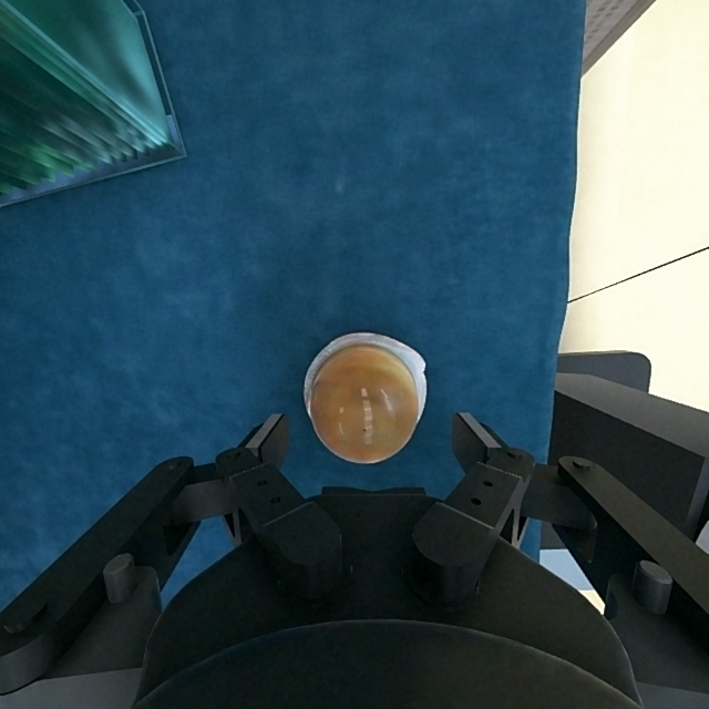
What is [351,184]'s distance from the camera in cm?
18.3

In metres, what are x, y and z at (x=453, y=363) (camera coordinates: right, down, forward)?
(0.072, 0.007, 0.203)

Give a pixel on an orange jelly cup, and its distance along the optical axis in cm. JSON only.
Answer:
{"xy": [370, 373], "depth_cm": 15.7}

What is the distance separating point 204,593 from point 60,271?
250mm

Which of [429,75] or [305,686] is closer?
[305,686]

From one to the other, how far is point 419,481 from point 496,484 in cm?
15.9

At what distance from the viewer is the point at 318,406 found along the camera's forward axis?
0.161m

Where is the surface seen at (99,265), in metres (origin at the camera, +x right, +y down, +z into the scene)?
(-0.178, -0.062, 0.196)

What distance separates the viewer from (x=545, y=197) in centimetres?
18.2

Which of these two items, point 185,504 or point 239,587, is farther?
point 185,504

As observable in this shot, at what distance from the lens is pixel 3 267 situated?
0.197 m

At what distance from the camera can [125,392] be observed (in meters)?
0.212

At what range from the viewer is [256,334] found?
20.2cm

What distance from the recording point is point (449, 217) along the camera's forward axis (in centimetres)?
18.5

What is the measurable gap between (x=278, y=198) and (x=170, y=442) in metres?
0.198

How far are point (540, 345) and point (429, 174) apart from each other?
0.139 m

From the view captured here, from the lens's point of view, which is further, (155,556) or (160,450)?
(160,450)

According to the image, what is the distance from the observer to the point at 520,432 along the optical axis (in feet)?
0.693
